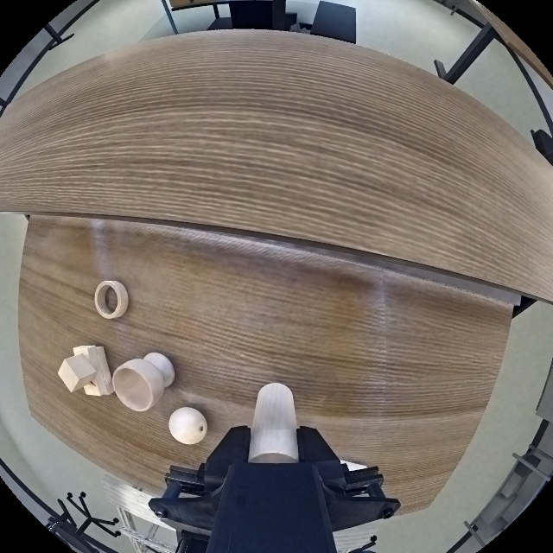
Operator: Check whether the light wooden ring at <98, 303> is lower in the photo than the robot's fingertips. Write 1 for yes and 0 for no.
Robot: 0
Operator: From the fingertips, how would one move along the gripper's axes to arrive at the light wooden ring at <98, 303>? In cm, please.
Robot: Left 20.2 centimetres / up 7.3 centimetres / forward 9.2 centimetres
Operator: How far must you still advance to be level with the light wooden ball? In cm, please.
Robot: 6.9 centimetres
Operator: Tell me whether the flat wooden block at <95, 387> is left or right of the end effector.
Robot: Left
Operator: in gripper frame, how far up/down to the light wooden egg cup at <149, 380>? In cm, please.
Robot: Up 1.1 centimetres
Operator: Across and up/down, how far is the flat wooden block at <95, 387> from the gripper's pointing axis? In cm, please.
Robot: Left 21.0 centimetres / down 2.7 centimetres
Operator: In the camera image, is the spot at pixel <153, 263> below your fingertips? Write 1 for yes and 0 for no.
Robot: 0
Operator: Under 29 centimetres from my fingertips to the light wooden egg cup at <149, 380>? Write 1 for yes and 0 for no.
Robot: 1
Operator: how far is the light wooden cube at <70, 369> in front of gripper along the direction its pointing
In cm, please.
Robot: 4.7 centimetres
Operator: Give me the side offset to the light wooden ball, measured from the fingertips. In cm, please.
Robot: Left 8.9 centimetres
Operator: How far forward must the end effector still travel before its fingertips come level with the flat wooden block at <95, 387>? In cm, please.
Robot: 7.9 centimetres
